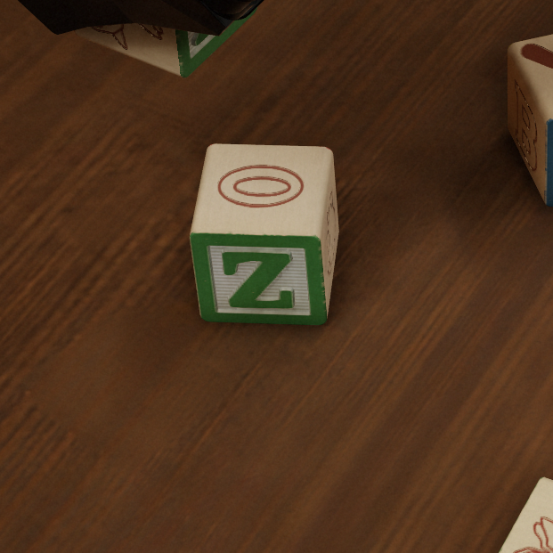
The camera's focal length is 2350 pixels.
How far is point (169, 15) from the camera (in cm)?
47.4
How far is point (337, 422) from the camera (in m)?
0.53
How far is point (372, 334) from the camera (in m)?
0.55
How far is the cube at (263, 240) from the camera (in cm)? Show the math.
Actual span ~ 4.2 cm
Edge pixels: (262, 323), (266, 145)
Span in the image = sqrt((266 - 262)**2 + (323 - 145)**2) = 178 px
Depth = focal length * actual span / span in the image = 2350 * 4.2 / 178 = 55.4 cm
